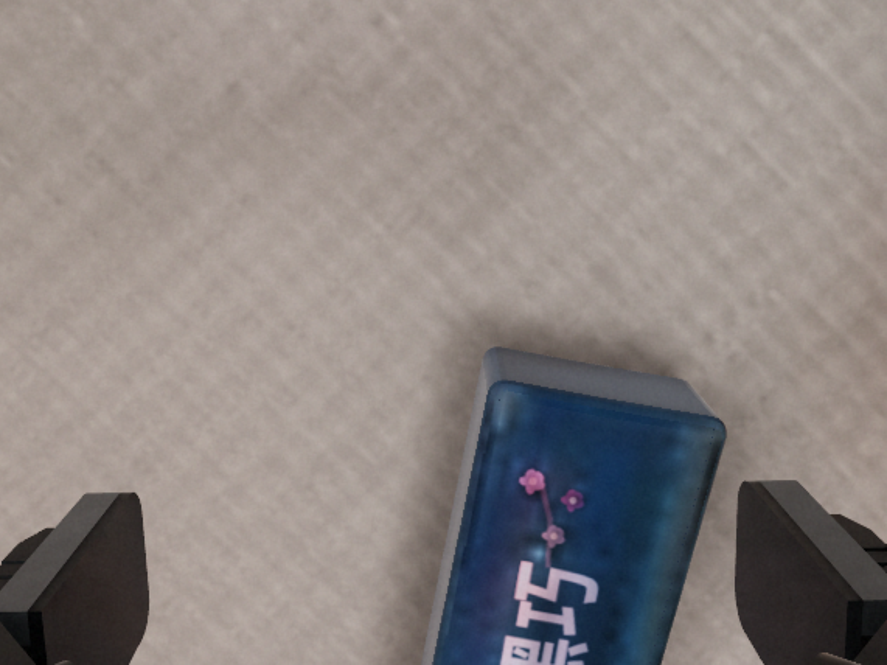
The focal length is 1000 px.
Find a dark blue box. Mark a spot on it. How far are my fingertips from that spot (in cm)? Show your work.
Where the fingertips would meet: at (437, 531), depth ≈ 15.1 cm
Dark blue box: at (611, 516), depth ≈ 23.6 cm
Ahead = object depth − fingertip depth = 23.6 − 15.1 = 8.5 cm
Right of the fingertips ≈ 4.5 cm
Down from the fingertips ≈ 1.7 cm
Straight-line distance = √(ahead² + right² + down²) = √(8.5² + 4.5² + 1.7²) = 9.8 cm
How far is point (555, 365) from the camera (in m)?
0.26
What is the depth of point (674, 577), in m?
0.24
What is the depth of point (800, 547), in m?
0.12
